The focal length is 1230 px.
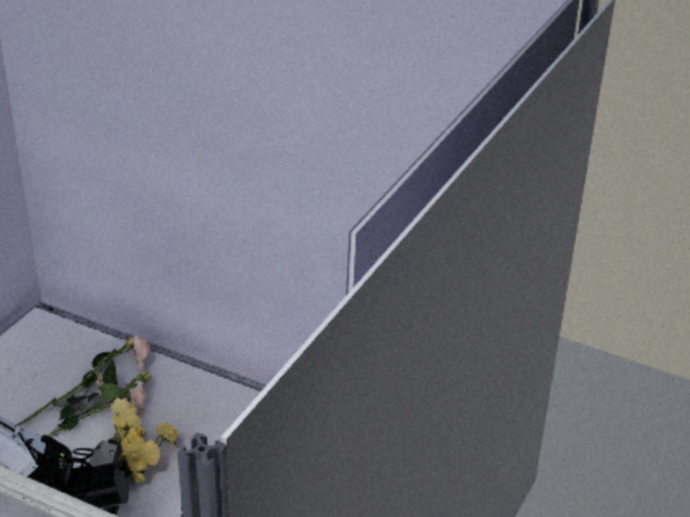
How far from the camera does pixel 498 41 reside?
6.250 feet

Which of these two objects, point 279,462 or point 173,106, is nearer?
point 279,462

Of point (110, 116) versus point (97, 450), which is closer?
point (97, 450)

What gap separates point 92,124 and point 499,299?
41.75 inches

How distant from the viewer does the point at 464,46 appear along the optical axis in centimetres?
193.7

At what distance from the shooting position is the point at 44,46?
7.770ft

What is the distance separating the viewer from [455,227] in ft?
4.648

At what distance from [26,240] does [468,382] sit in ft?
4.377

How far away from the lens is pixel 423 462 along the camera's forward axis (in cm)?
158.5

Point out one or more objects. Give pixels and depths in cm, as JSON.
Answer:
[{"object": "pale pink flowers", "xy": [106, 392], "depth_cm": 247.7}]

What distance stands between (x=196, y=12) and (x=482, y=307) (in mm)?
846

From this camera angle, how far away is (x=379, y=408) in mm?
1356

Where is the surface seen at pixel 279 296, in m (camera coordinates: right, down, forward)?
(-0.128, 0.074, 2.411)

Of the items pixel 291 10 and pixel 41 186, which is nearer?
pixel 291 10

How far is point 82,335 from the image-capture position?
8.788 feet

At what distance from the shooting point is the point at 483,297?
1616 mm

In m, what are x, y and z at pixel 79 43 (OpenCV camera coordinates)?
(-0.501, -0.406, 2.322)

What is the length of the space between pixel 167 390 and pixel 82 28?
0.751m
